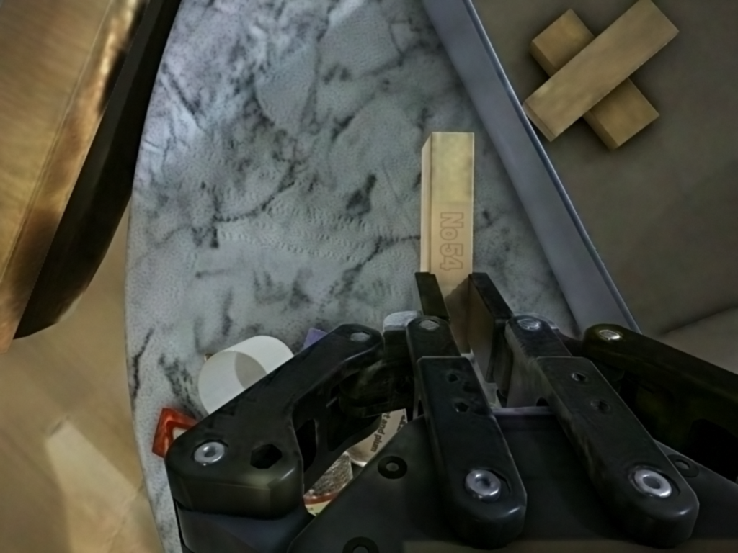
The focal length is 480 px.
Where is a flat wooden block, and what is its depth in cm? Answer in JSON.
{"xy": [590, 86], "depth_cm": 24.7}
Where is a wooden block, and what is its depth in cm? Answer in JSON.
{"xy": [452, 264], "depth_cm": 16.4}
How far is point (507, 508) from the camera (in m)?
0.067
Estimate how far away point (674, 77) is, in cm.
26.6
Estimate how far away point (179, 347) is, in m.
0.339
